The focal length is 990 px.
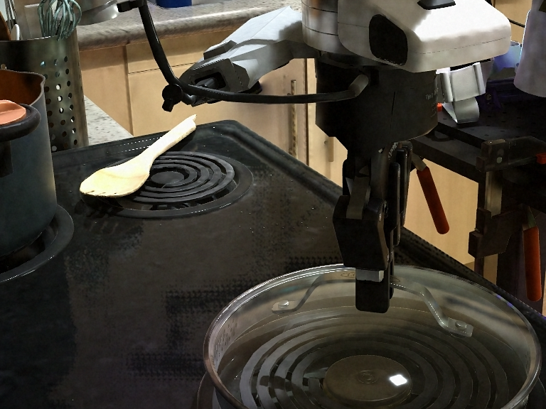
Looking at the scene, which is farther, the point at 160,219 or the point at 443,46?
the point at 160,219

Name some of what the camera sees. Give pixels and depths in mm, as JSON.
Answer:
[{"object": "whisk", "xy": [45, 29], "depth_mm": 1157}, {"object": "light wooden utensil", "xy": [111, 184], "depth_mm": 1038}]

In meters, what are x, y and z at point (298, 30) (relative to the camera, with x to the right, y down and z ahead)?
(0.016, -0.107, 0.611)

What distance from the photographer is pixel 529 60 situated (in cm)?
120.6

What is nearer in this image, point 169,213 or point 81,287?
point 81,287

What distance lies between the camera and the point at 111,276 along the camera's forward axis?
2.880 feet

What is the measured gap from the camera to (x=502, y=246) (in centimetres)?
111.3

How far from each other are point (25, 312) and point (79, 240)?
0.459 ft

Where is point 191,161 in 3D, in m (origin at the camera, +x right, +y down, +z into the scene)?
(-0.091, -0.048, 1.106)

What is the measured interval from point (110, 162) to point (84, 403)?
19.03 inches

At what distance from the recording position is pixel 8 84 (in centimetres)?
99.4

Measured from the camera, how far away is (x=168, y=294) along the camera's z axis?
84.4 cm

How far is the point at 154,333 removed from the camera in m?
0.79

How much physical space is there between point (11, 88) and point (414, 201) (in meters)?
1.56

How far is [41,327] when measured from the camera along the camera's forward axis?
799mm

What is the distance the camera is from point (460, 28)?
51.8 centimetres

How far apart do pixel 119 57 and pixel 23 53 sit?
829 millimetres

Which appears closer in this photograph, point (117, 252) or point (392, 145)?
point (392, 145)
